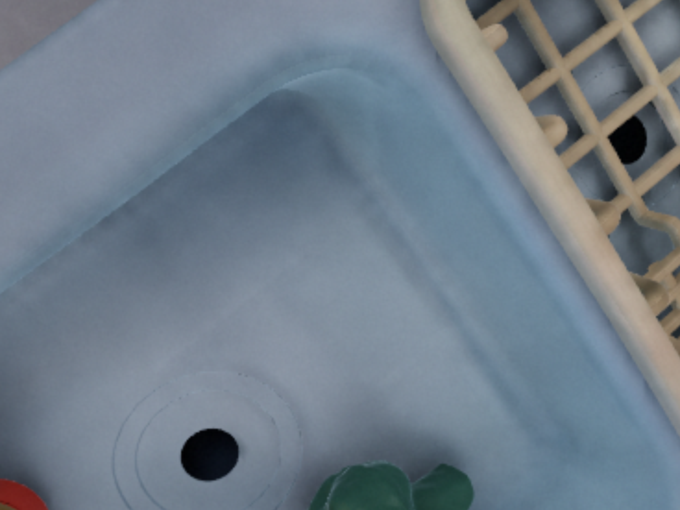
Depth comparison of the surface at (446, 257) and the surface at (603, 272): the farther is the surface at (446, 257).
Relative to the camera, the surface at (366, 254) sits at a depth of 18.5 cm.
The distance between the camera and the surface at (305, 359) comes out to 18.6 cm.
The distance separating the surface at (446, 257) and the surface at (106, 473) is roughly 12.3 cm.
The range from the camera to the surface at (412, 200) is 16.8 cm.
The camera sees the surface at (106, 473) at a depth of 17.8 cm.
